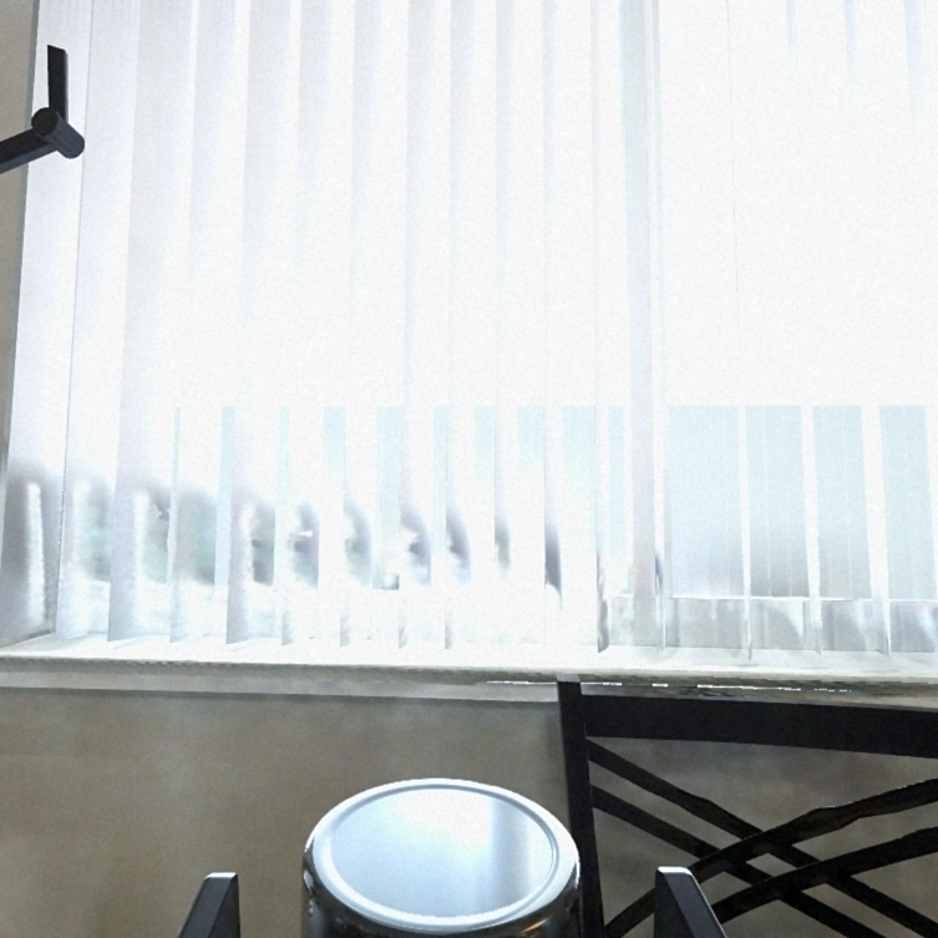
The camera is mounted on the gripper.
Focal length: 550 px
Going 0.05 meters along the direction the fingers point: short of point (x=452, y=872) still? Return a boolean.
False
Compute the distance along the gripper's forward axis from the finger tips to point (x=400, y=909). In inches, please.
0.5
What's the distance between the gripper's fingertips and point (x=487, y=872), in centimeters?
4.2
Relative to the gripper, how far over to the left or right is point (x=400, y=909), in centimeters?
1.1 left
